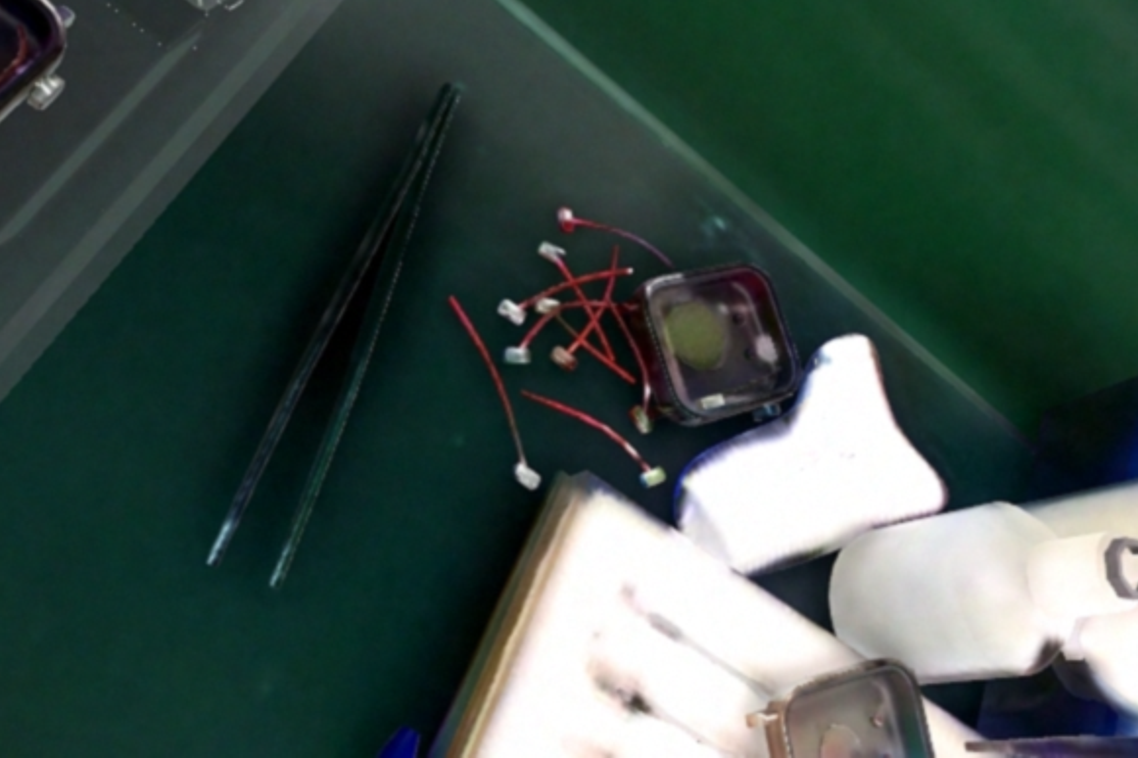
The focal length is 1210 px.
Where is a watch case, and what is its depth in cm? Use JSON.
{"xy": [729, 355], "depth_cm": 30.8}
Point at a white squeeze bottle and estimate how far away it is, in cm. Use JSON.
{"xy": [898, 578], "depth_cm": 28.6}
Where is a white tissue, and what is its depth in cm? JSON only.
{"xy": [821, 453], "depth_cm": 31.0}
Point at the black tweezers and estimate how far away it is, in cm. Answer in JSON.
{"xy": [429, 132], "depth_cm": 26.4}
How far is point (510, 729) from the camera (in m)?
0.232
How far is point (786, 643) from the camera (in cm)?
27.8
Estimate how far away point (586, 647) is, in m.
0.246
